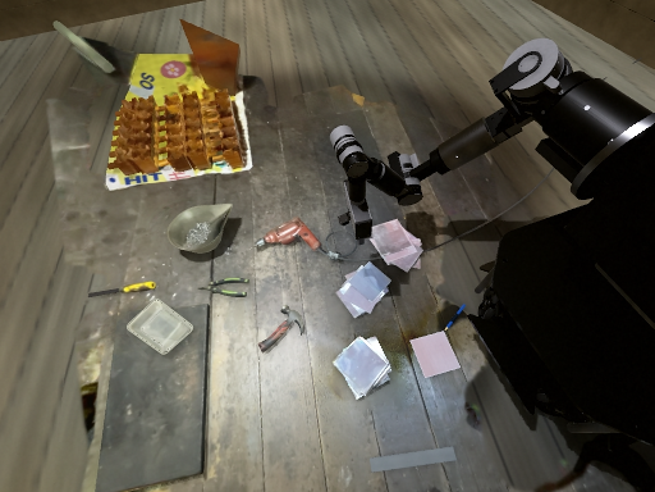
Work out how far the spot at pixel (186, 410) is from the camera's viewpoint. Use centimeters. Just the number.
90.5
How far from the camera would you say the grey scoop bowl at (211, 214) is? Use centimeters. Just the number.
124.0
Camera-to-red electric drill at (278, 235) range? Use centimeters. Just the number.
118.1
From the viewpoint of this shot, is the spot at pixel (247, 281) under 60 cm away?
No
Assess if the spot at pixel (372, 359) is at a larger distance from the camera than the spot at pixel (143, 283).
No
